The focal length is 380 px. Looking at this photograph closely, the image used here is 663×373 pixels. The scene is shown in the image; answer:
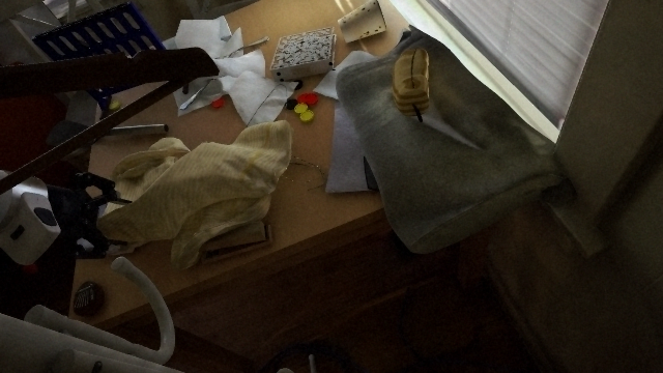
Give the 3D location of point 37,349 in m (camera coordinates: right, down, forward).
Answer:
(-0.192, 0.107, 0.246)

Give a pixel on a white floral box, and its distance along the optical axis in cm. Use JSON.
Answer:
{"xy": [282, 76], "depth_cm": 95.1}

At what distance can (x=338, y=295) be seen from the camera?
1.386m

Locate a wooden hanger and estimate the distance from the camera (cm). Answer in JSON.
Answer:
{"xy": [182, 61], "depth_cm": 29.3}

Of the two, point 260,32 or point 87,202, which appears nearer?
point 87,202

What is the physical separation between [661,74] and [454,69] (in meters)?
0.382

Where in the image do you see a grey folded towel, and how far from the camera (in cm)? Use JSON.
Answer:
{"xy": [469, 130], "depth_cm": 66.3}

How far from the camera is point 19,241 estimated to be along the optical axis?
0.483 metres

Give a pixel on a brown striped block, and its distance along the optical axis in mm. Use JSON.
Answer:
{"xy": [403, 83], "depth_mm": 646}

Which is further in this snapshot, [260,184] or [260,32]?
[260,32]

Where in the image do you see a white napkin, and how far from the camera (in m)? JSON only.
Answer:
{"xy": [206, 40], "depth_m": 1.074}

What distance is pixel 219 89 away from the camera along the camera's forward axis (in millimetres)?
989

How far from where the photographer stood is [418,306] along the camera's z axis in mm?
1297

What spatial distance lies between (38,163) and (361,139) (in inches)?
20.83

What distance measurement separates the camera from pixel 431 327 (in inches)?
49.15

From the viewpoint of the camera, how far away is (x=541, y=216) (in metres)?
0.736

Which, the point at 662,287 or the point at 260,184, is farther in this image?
the point at 260,184

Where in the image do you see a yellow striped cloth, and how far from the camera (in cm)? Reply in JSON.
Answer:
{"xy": [194, 195], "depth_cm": 68.7}

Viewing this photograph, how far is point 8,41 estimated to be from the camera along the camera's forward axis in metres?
1.659

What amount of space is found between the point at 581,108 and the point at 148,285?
0.611 m

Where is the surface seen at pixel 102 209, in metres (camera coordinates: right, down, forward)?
(-0.510, 0.052, 0.836)

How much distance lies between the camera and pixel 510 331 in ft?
3.897

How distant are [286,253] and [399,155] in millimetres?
276
